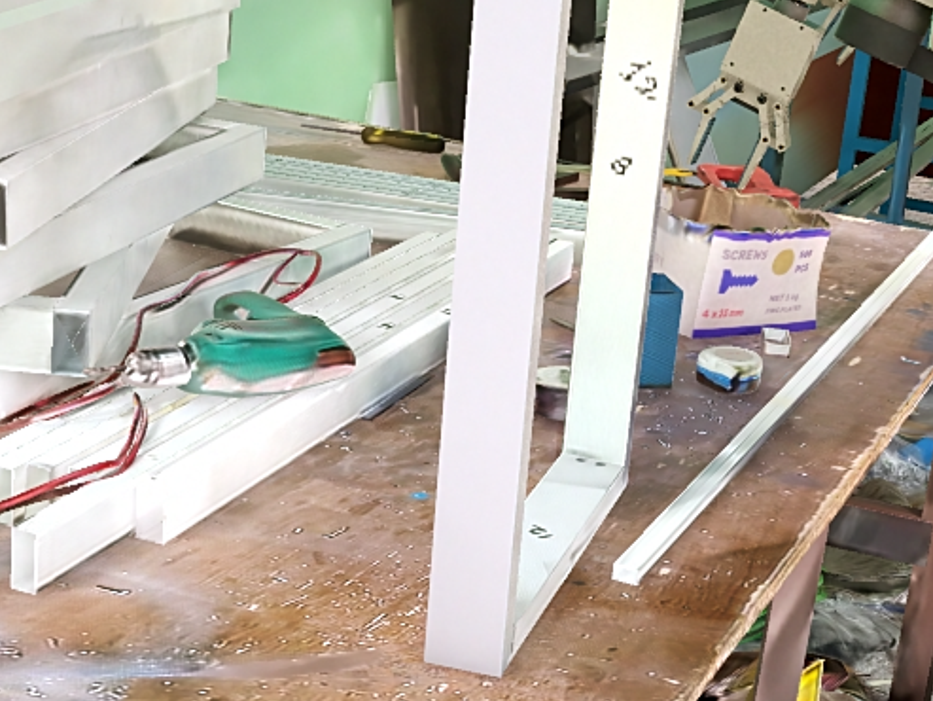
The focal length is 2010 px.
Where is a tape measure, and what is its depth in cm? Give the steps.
Pixel: (727, 374)
Edges: (696, 368), (760, 373)
Size in pixels = √((760 − 696)² + (373 − 368)²) = 64 px
Real size ≈ 5.8 cm
Distance = focal length × real size ÷ size in pixels = 2010 × 5.8 ÷ 64 = 182.2 cm
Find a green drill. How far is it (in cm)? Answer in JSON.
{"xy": [294, 347], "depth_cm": 154.4}
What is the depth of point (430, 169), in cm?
251.9
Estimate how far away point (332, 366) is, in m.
1.561
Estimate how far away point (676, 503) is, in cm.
150.5
